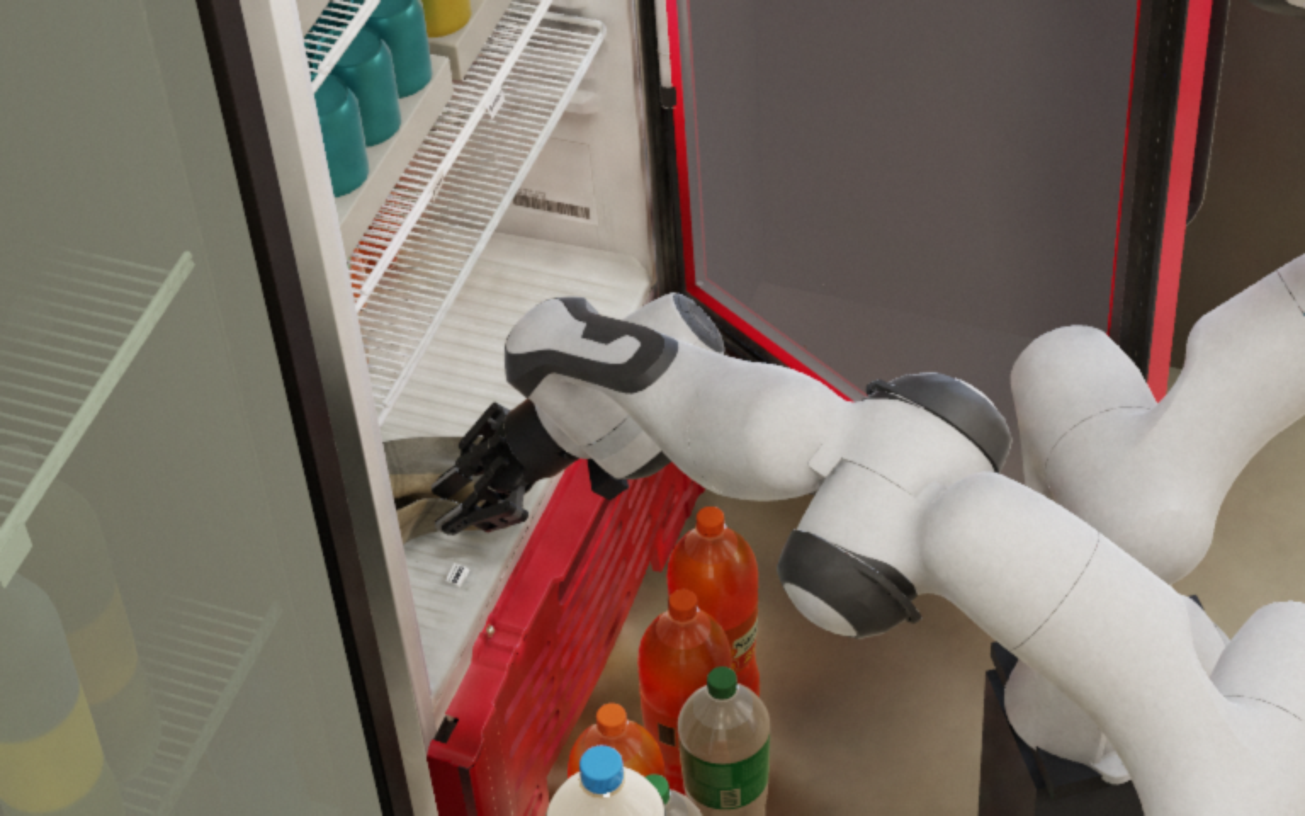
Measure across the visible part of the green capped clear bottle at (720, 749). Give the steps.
Actual size ≈ 9.0 cm
Opposite edges: (679, 749), (769, 749)
Size in the image = 769 − 679 = 90 px
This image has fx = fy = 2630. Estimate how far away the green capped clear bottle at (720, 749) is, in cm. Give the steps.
Distance = focal length × actual size ÷ size in the image = 2630 × 9.0 ÷ 90 = 263.0 cm
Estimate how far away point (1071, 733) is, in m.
2.334
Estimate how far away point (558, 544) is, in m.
2.648
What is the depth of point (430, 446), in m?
2.630
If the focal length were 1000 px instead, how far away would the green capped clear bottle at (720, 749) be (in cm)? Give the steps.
Distance = focal length × actual size ÷ size in the image = 1000 × 9.0 ÷ 90 = 100.0 cm
